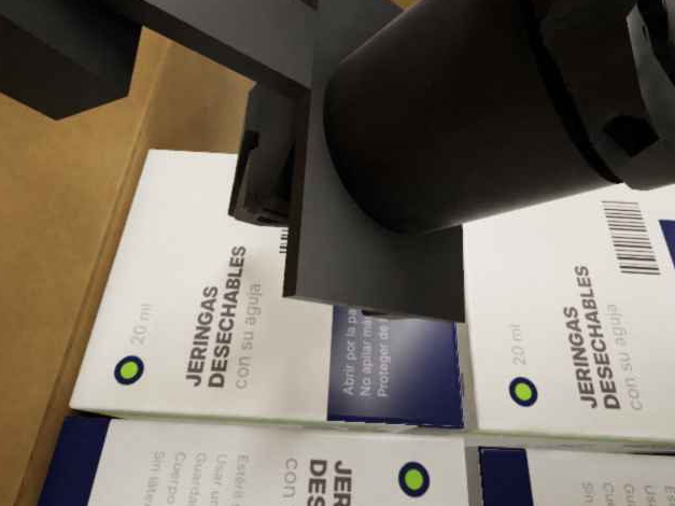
Input: Point (510, 165) closer than point (279, 364)? True or false?
Output: True.
Input: Which lies at a shorter distance from the camera: point (403, 163) or point (32, 202)? Reply in plain English.
Output: Point (403, 163), it seems.
Input: Please estimate how far point (510, 165) lies from point (279, 364). Reply in plain English.
Output: It comes to 150 millimetres.
Input: Quick check: how far is point (403, 163) from point (352, 356)? Reply in plain English.
Output: My estimate is 128 millimetres.
Input: Determine whether point (352, 356) is located at a distance greater than 100 millimetres from the camera. True or false?
Output: True.
Input: how far apart point (402, 331) and point (32, 202)
Reply in plain English.
Output: Around 177 millimetres.
Input: What is the depth value of point (402, 331)? Reply in plain English.
Output: The camera is 208 millimetres from point (402, 331).
